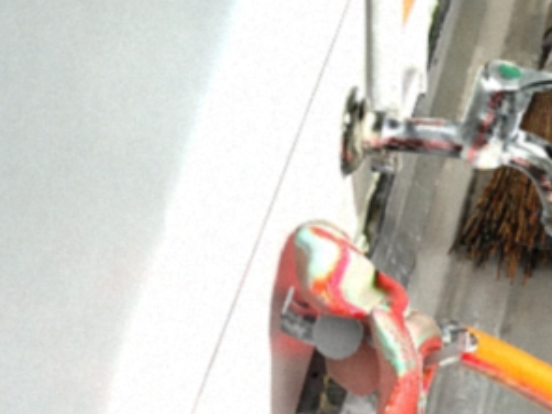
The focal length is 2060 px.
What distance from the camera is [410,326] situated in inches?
34.64

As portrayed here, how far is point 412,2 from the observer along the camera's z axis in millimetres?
1105

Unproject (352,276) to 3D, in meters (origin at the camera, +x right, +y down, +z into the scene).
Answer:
(0.033, 0.030, 0.877)

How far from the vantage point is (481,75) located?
39.86 inches

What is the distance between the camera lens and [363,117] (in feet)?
3.397

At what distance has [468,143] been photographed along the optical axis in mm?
1027

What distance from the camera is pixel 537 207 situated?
1.274 m

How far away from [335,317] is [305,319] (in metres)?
0.027

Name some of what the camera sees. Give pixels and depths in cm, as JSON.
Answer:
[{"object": "chrome tap lever", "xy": [515, 90], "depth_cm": 100.6}]

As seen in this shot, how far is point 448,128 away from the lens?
103.3 cm

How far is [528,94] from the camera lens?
1.011m

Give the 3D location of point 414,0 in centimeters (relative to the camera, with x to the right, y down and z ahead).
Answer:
(7.7, -11.5, 114.3)

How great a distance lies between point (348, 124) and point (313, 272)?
0.166m
